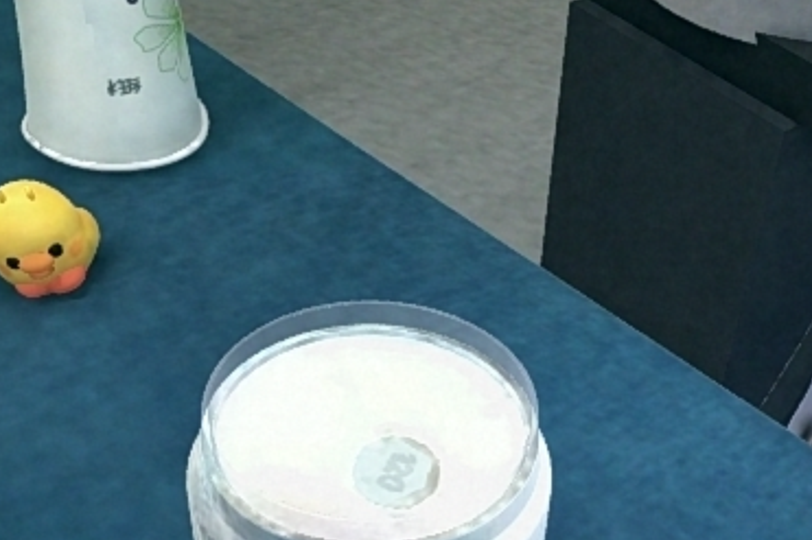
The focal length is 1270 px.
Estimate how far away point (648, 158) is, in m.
0.601
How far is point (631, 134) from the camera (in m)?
0.605
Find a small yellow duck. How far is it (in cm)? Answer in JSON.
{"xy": [18, 245], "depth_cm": 38.5}
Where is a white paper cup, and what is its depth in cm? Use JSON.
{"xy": [93, 81], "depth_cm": 43.3}
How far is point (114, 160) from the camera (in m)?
0.452
